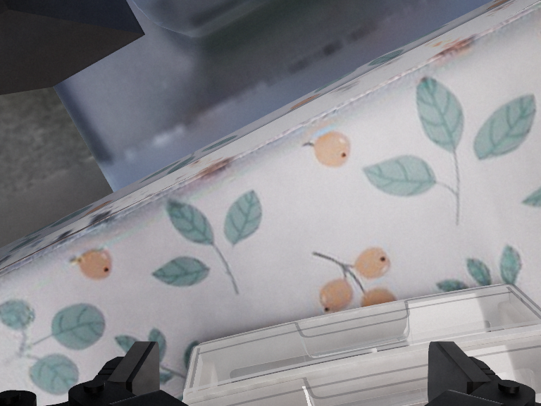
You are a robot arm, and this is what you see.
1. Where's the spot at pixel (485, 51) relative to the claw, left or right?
right
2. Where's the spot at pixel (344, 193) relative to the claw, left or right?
right
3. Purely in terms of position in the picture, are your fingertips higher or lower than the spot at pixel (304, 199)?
lower
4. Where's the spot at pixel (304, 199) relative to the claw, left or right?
right
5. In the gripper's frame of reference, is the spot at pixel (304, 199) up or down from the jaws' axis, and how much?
up: 41 mm
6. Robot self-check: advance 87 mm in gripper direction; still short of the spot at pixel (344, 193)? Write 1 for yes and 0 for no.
1
